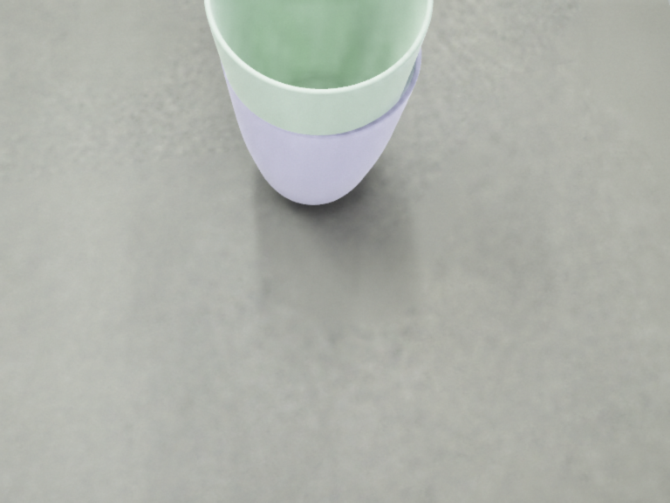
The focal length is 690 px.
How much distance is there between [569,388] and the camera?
34.6 centimetres

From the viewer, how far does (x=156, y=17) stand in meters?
0.40

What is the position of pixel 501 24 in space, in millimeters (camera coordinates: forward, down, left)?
(409, -134, -98)

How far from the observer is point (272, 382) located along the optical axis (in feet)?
1.11

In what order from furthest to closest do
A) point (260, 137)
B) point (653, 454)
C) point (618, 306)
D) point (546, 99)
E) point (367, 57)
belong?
point (546, 99)
point (618, 306)
point (653, 454)
point (367, 57)
point (260, 137)

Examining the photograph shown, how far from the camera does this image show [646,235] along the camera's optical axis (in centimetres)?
37.4

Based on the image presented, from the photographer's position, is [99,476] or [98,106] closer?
[99,476]

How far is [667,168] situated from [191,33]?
27.9 cm

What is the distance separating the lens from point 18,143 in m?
0.37

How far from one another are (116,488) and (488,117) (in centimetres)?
27.2

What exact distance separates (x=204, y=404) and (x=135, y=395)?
33mm

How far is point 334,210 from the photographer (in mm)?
366

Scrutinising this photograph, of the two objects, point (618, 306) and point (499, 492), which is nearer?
point (499, 492)

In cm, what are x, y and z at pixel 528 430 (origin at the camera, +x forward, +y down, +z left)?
(33.8, 8.8, -9.4)

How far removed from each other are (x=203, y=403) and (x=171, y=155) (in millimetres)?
132

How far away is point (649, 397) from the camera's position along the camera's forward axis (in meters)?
0.35

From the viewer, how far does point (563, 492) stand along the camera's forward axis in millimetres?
331
